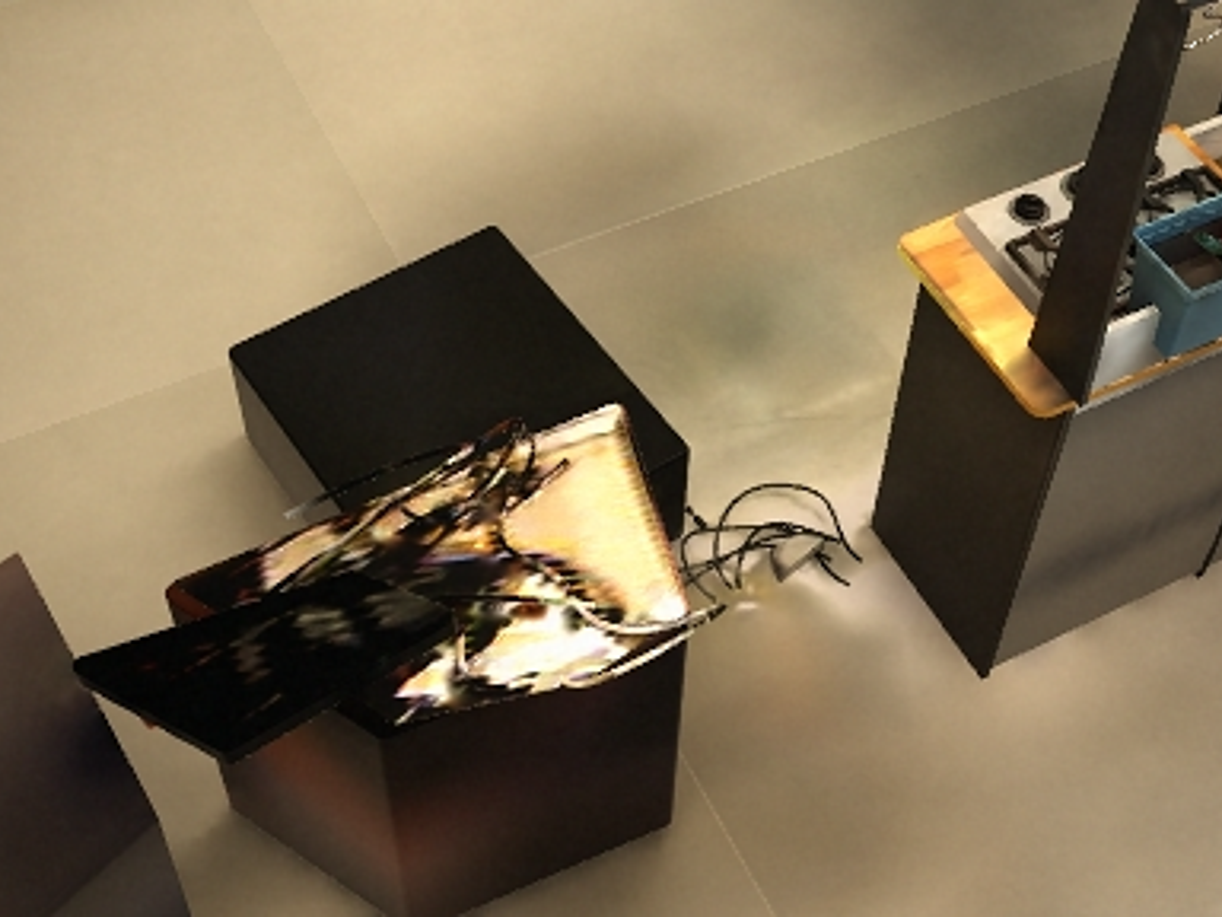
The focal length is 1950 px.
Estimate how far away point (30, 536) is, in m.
2.614
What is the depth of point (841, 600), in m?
2.571
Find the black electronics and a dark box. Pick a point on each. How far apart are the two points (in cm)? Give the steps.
Black electronics: at (342, 635), depth ~ 191.9 cm
Dark box: at (517, 708), depth ~ 197.2 cm
Difference in the image plane ~ 18.8 cm
Depth difference = 197.2 - 191.9 = 5.3 cm
Straight-line distance = sqrt(difference in the image plane**2 + depth difference**2) = sqrt(18.8**2 + 5.3**2) = 19.5 cm
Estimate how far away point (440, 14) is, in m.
3.266
